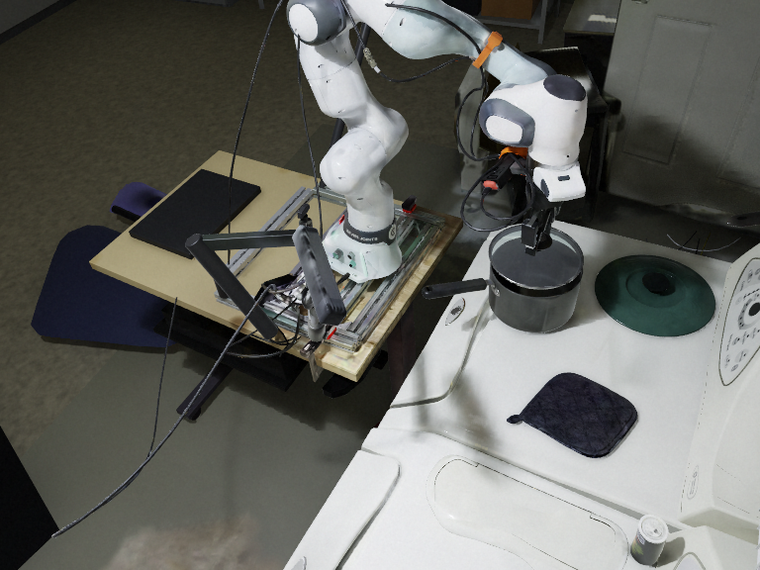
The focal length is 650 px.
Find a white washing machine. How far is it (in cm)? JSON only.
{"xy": [328, 525], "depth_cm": 118.1}
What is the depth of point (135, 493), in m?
2.198
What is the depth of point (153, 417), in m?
2.409
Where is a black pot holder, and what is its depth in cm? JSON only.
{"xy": [600, 422], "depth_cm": 121.0}
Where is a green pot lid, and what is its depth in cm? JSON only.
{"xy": [676, 291], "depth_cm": 141.1}
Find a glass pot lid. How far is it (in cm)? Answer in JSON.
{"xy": [560, 254], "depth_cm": 131.1}
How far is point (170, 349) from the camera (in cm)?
263.1
